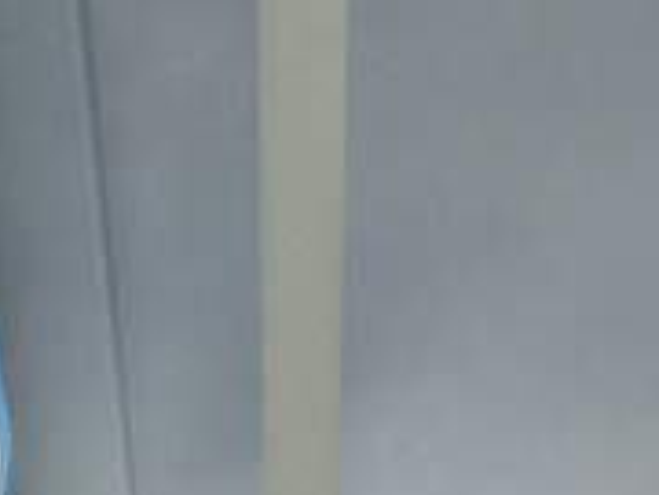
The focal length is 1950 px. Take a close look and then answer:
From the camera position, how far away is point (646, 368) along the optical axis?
2.026 feet

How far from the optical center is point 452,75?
0.529 m

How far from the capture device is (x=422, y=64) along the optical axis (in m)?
0.526

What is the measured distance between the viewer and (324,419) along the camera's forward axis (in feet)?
0.336

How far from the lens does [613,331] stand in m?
0.605

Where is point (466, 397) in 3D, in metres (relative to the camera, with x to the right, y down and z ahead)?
(0.044, 0.048, 0.627)

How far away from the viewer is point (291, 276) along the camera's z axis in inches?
3.92

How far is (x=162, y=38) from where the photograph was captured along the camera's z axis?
51.9 cm

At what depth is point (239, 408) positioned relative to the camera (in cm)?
63.1

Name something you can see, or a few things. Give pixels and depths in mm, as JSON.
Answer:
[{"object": "thin pale notebook", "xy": [294, 38], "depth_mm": 95}]

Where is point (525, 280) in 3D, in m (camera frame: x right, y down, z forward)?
(0.059, 0.010, 0.588)
